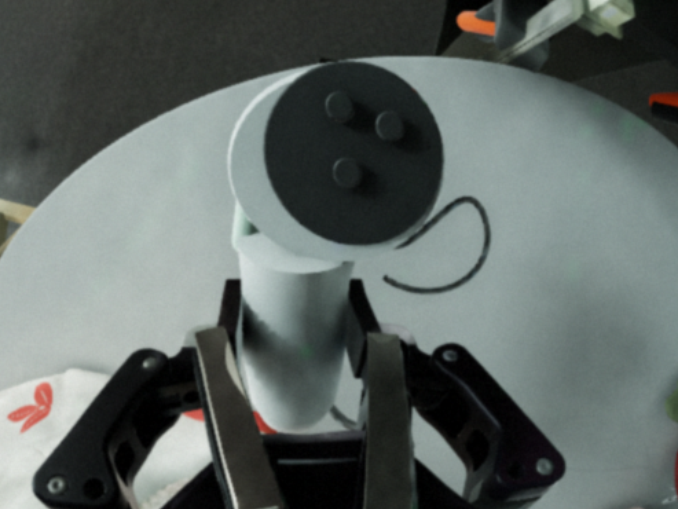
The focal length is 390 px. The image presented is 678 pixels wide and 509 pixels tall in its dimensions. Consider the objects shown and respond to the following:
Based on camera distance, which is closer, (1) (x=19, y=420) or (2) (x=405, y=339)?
(2) (x=405, y=339)

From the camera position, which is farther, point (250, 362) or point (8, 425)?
point (8, 425)

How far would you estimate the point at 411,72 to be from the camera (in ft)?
0.658

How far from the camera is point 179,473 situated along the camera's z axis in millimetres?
173

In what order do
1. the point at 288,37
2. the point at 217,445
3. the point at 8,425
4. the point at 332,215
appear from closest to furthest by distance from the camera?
the point at 217,445 → the point at 332,215 → the point at 8,425 → the point at 288,37

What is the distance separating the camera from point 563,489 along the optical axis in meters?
0.259

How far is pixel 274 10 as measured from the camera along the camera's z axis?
84.5 centimetres

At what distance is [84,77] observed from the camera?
87.4cm

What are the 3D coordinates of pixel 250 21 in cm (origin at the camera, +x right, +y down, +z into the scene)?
(-20.6, -60.2, 85.1)

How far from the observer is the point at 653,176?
0.208 m

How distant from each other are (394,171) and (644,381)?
0.294 metres

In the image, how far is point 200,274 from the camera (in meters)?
0.226

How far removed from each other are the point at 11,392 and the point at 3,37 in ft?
4.619

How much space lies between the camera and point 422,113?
0.115 metres

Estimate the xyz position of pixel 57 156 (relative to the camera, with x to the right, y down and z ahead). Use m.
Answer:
(-0.849, -0.298, 0.923)

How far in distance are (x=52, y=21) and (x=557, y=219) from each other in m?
1.403

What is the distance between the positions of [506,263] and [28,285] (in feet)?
1.129

